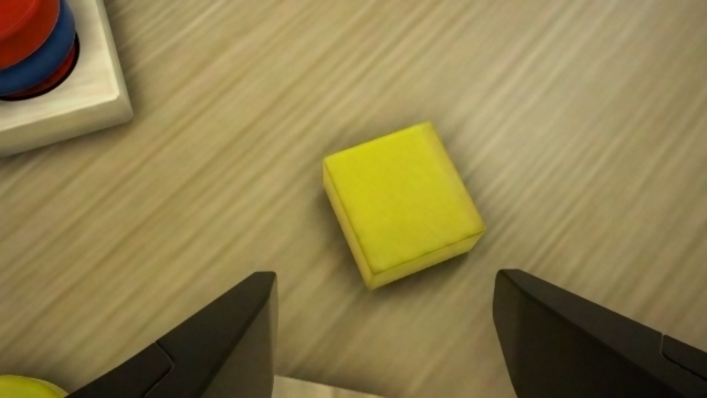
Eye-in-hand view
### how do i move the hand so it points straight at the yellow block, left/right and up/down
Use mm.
5mm right and 11mm up, roughly.

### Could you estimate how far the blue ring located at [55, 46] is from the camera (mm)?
The blue ring located at [55, 46] sits about 147mm away.

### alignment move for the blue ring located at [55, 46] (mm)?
Translate 79mm left and 42mm up.

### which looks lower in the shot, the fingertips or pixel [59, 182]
The fingertips are lower in the shot.

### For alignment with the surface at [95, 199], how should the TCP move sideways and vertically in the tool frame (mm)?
It needs 72mm left and 3mm up.

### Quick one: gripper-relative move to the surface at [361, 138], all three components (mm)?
1mm left, 16mm up and 62mm forward, relative to the hand.

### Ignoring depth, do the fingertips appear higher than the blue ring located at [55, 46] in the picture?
No.

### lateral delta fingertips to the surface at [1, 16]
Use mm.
Looks like 85mm left.

